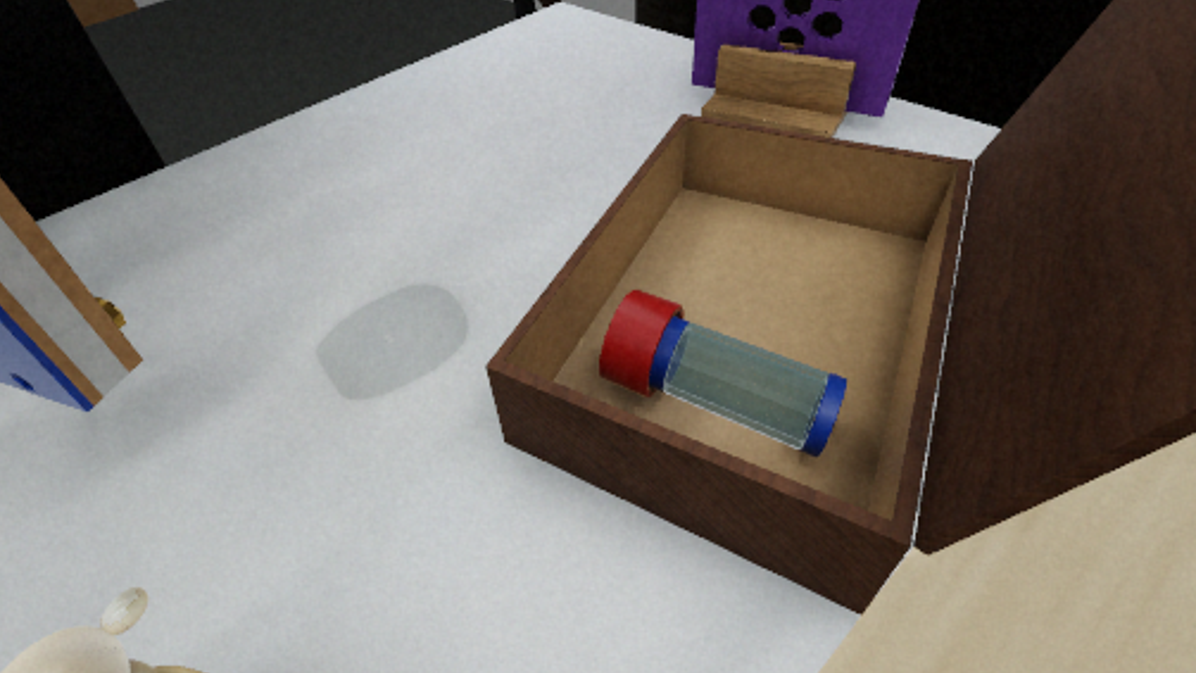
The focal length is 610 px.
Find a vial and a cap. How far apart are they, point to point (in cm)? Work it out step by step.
Vial: at (695, 355), depth ≈ 22.7 cm
Cap: at (628, 369), depth ≈ 23.3 cm
Gap in the image plane ≈ 2.5 cm
Depth gap = 23.3 - 22.7 = 0.6 cm
Straight-line distance = √(gap in the image plane² + depth gap²) = √(2.5² + 0.6²) = 2.6 cm
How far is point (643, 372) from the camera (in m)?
0.230
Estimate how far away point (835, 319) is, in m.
0.271
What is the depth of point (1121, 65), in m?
0.183
